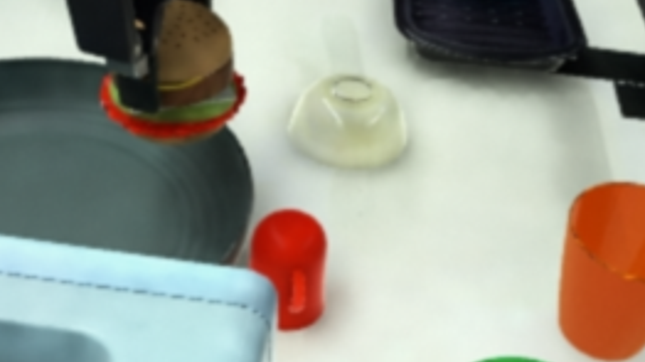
**Which sits further from the lens, the orange cup at x=604, y=309 or the spot at x=505, y=195?**
The spot at x=505, y=195

**Quick one: depth of the burger toy at x=205, y=104? Use centimetres.**
49.7 cm

**How far does the spot at x=244, y=188 lie from the point of view of this shot? Use centimetres.**
54.0 cm

**How far off is the spot at x=244, y=188 from the upturned white bowl at x=326, y=119? Use centimetres.**
8.4 cm

**For my depth test, please say which of the spot at x=299, y=43 and the spot at x=237, y=151 is the farther object.**
The spot at x=299, y=43

**So how far is the spot at x=505, y=195 from the burger toy at x=205, y=104? Use centimetres.**
21.4 cm

**What's the camera's distance to the upturned white bowl at x=326, y=119? Use centimetres.**
59.3 cm

